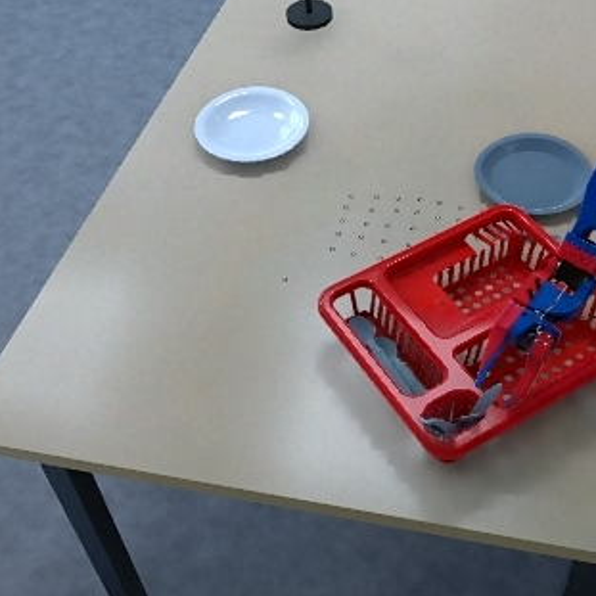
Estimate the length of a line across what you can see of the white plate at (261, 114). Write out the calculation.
Physical size ≈ 16.8 cm
Edge pixels: (195, 124), (308, 124)
Size in the image = 308 − 195 = 113 px
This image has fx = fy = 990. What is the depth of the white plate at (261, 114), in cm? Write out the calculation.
Depth = focal length × physical size ÷ size in the image = 990 × 16.8 ÷ 113 = 147.2 cm
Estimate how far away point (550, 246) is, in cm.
122.8
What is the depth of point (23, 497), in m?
1.927
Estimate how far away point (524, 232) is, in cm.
132.3
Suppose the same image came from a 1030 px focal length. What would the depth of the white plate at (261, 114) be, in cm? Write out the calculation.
Depth = focal length × physical size ÷ size in the image = 1030 × 16.8 ÷ 113 = 153.1 cm
